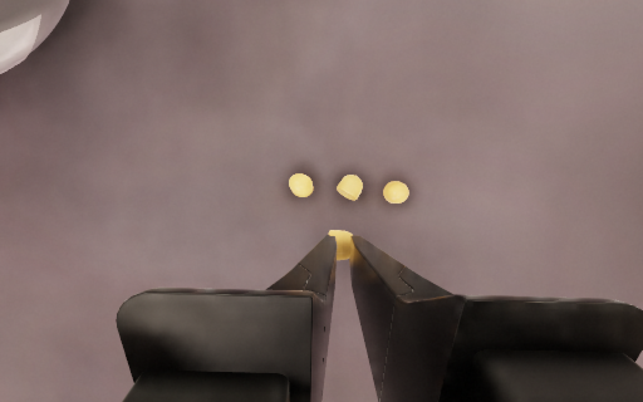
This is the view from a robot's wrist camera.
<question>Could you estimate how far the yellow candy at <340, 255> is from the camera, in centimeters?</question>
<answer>~10.5 cm</answer>
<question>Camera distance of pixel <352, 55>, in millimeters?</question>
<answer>~145 mm</answer>
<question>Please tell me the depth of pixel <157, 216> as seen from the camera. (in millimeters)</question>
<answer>~151 mm</answer>
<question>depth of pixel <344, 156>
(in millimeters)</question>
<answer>~148 mm</answer>
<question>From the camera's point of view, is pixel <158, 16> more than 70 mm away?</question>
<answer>Yes</answer>
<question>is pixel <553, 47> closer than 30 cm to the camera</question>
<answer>Yes</answer>
